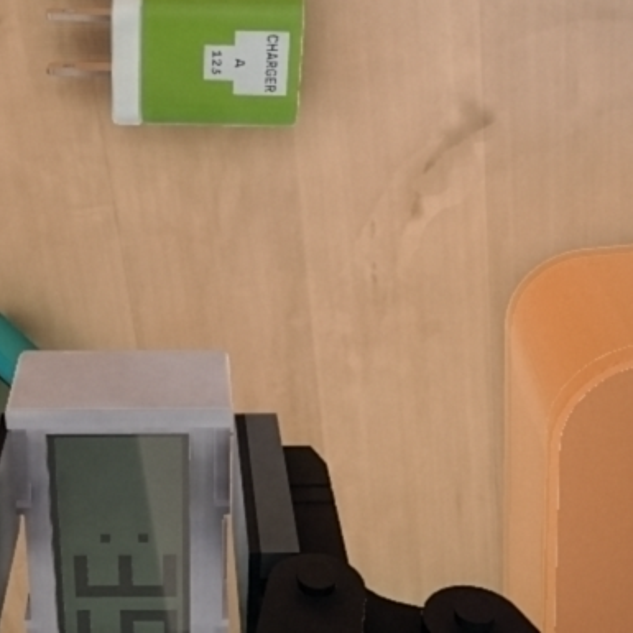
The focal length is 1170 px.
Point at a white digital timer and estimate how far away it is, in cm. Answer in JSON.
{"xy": [117, 420], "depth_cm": 17.2}
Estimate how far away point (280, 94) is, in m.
0.254
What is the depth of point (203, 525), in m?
0.183
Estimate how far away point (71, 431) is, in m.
0.176
